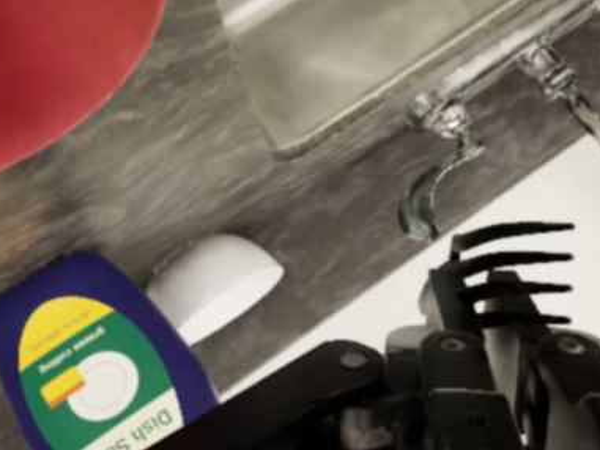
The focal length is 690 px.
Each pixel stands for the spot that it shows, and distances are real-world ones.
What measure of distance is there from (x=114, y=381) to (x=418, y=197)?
279 mm

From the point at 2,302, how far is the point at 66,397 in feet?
0.22

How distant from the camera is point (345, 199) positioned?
64.9 cm

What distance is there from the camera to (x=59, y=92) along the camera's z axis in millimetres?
148

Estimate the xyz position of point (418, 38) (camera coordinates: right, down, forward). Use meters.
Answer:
(0.098, -0.154, 0.558)

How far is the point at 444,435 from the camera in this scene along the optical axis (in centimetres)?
9.0

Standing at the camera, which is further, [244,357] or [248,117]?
[244,357]

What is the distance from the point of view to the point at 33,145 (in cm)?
14.7

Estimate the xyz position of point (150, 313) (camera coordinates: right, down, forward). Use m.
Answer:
(-0.089, 0.053, 0.419)

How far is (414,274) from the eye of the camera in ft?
2.12

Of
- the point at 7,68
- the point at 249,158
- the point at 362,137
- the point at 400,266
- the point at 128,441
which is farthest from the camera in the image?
the point at 400,266

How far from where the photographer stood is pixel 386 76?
0.55 meters

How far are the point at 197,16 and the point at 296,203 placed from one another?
1.169 ft

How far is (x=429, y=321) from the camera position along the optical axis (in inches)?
6.41

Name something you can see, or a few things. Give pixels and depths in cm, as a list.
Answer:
- white bowl [237, 274]: 51.1 cm

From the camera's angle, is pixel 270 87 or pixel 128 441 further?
pixel 270 87

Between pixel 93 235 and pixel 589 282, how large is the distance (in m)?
0.45

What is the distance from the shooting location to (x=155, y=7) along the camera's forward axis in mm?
130
